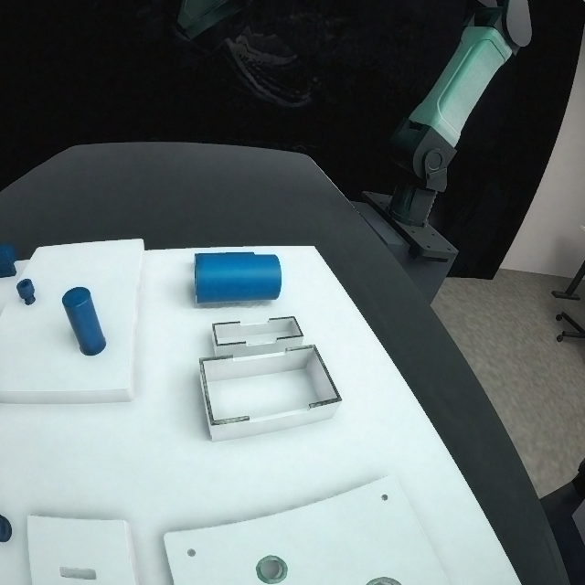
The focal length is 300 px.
Given point (462, 52) and the large blue cylinder at pixel (222, 282), return the one closer to the camera. Answer: large blue cylinder at pixel (222, 282)
What is the distance between the camera and point (16, 441) in metres? Roughly is fine. Number only. Answer: 0.10
Depth estimate for point (67, 208), please. Measure in metres. Roughly is fine. Number only. Answer: 0.30
What's the distance between the large blue cylinder at pixel (222, 282) and point (462, 52) in metres? Roughly is fine. Number only. Answer: 0.43
Check: point (443, 461) nearer than 0.057 m to camera? Reply YES or NO. Answer: NO.
distance point (464, 559) and point (67, 208)
Measure in metres. Roughly is fine. Number only. Answer: 0.49
Point (373, 221) is further than point (1, 414) by how much in metres? Roughly is fine. Number only. Answer: 0.32
Quick check: how far is point (16, 441) from point (373, 221) in metres? Roughly is fine. Number only. Answer: 0.46
